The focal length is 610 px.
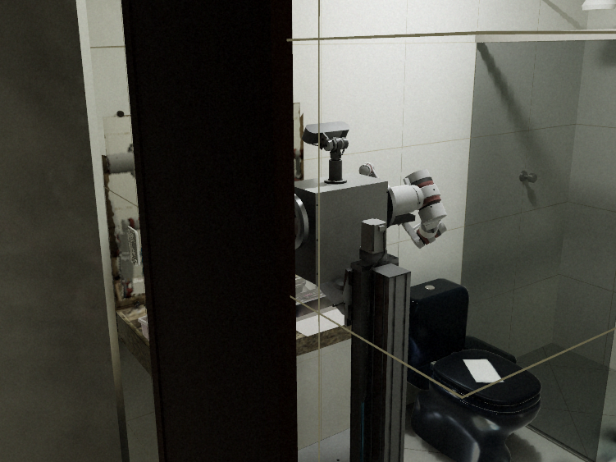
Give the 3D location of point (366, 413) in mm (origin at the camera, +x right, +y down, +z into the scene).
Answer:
(172, 541, 1830)

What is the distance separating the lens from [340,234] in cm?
177.5

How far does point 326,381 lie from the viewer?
9.610ft

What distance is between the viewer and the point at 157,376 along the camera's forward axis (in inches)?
71.94

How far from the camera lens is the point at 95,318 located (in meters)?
2.180

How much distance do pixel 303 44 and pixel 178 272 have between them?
4.094 feet

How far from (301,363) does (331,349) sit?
175 millimetres

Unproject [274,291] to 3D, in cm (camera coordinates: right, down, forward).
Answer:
(-6.4, 11.4, 114.0)

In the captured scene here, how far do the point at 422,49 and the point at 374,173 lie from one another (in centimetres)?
75.7

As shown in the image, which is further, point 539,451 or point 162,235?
point 539,451

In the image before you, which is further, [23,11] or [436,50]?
[436,50]

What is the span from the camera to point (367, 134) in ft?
8.900

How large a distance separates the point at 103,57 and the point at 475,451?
2304 mm

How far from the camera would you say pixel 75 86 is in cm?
195.0

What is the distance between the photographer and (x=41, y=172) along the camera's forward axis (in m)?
1.952

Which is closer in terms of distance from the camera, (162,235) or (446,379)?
(162,235)

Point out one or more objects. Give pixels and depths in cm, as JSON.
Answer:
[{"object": "white paper", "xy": [482, 368], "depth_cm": 285.0}, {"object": "black toilet", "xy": [471, 425], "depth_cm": 273.4}]

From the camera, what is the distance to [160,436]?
1.902m
